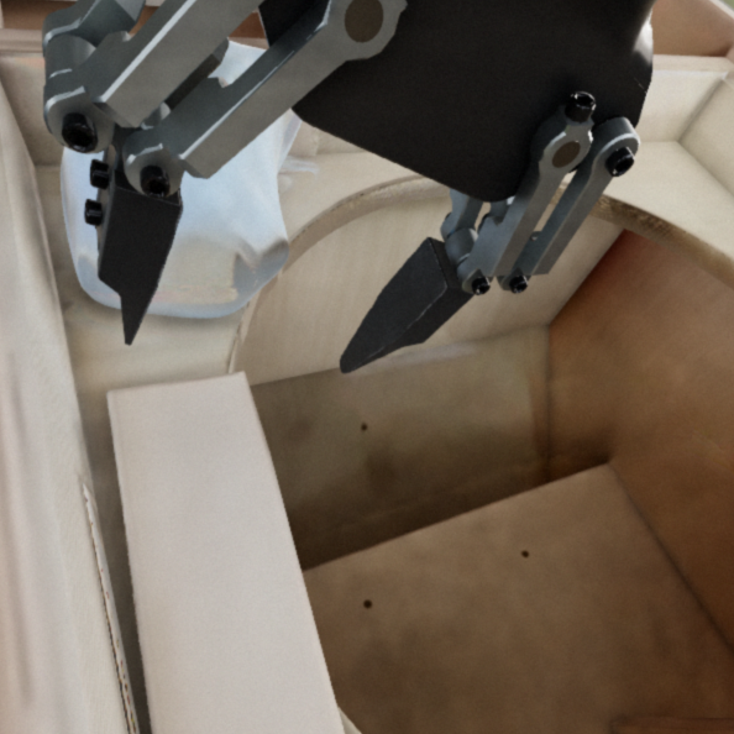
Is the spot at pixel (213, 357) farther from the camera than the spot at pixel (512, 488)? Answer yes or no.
No
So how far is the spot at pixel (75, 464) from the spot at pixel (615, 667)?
~53.7 centimeters
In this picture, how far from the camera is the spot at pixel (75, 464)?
~16.2 centimeters
